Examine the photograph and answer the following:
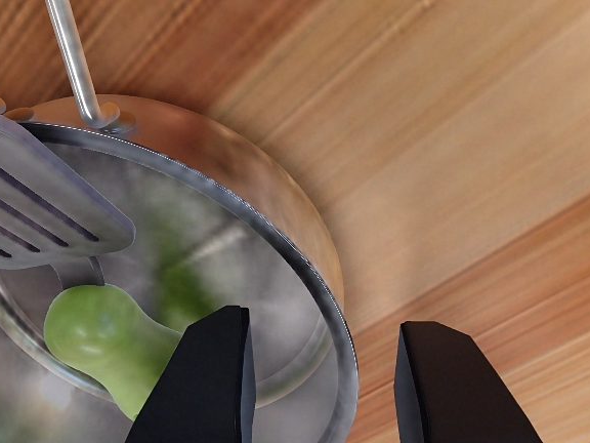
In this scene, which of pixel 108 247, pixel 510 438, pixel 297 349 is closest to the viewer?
pixel 510 438

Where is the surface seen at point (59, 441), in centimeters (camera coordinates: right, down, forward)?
(-5.7, 5.4, 13.7)

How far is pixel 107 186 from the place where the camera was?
0.12 metres

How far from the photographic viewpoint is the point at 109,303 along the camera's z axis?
10.4 cm

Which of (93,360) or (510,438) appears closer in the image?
(510,438)

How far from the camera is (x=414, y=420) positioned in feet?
0.29

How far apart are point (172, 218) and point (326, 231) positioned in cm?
3.4

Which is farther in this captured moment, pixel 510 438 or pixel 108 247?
pixel 108 247

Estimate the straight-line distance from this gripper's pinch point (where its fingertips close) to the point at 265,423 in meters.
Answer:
0.04

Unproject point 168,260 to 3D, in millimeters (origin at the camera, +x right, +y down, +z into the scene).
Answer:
(-29, 9, 127)

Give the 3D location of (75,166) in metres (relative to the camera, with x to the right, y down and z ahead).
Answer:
(-0.046, -0.011, 0.117)

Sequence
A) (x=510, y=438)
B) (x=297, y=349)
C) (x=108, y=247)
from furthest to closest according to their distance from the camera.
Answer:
(x=297, y=349)
(x=108, y=247)
(x=510, y=438)

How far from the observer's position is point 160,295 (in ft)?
0.43

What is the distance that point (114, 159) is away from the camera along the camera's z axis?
11.4cm

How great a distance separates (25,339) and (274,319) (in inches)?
2.61

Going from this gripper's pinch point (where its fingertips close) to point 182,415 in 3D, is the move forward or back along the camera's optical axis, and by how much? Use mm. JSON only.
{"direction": "back", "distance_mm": 28}

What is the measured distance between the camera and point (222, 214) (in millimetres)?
118

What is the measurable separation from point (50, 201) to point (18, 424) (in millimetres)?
76

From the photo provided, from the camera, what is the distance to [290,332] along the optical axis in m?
0.13

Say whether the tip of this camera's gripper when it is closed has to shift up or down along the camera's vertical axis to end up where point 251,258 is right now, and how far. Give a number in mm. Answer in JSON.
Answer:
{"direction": "up", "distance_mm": 18}

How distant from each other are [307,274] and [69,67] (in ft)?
0.15

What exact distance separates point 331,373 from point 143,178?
5.7cm

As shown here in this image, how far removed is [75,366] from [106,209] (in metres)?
0.04

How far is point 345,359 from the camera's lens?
0.09 m

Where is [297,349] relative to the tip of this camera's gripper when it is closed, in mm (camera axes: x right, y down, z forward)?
(-6, 5, 22)

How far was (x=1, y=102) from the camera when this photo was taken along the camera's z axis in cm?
8.8

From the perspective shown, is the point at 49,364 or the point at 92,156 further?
the point at 49,364
